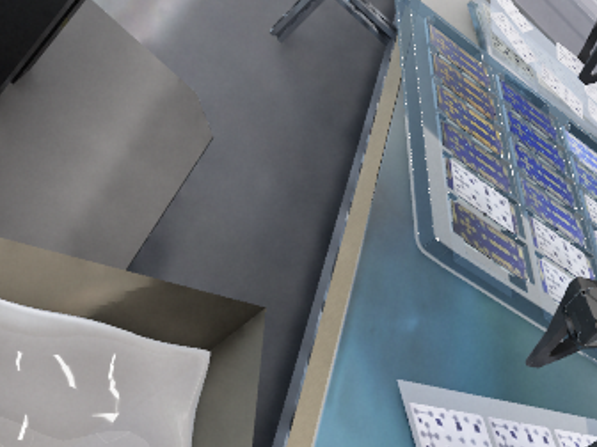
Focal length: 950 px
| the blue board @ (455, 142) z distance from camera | 90 cm |
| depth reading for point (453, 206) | 82 cm |
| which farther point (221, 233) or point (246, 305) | point (221, 233) |
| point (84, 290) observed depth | 90 cm |
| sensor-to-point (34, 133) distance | 122 cm |
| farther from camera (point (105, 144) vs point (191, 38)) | point (191, 38) |
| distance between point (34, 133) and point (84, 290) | 40 cm |
